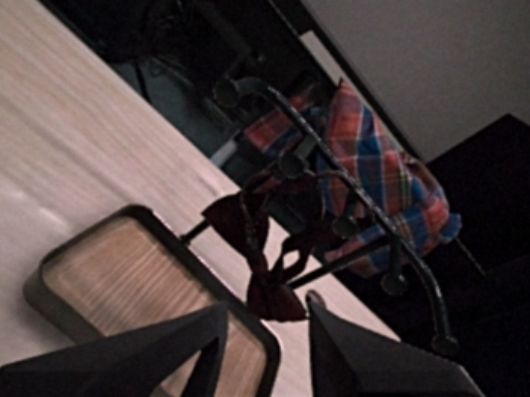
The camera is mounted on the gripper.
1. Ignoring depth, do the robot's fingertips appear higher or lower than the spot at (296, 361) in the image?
In the image, the robot's fingertips appear higher than the spot at (296, 361).
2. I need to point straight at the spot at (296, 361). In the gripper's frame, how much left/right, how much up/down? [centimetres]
Aligning the claw with the spot at (296, 361) in the gripper's own frame takes 1.3 cm to the right and 17.4 cm down.
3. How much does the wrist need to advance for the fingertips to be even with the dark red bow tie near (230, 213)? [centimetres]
Roughly 9.7 cm.
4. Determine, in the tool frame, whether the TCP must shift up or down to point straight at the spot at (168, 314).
In the gripper's own frame, the vertical direction toward the spot at (168, 314) is down.
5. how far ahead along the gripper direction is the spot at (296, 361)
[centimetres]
It's 18.9 cm.
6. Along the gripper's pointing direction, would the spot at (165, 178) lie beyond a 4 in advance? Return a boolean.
True
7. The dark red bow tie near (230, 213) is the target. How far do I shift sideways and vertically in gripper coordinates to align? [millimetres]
Move 36 mm to the left and 20 mm up.
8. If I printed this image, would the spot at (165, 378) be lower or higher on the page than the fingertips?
In the image, the spot at (165, 378) appears lower than the fingertips.
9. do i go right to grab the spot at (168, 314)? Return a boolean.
False
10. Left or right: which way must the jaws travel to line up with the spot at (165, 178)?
Should be left.
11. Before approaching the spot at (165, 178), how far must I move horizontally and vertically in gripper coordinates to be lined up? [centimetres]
The in-plane displacement from the gripper axis to the spot at (165, 178) amounts to 13.7 cm to the left and 3.1 cm up.
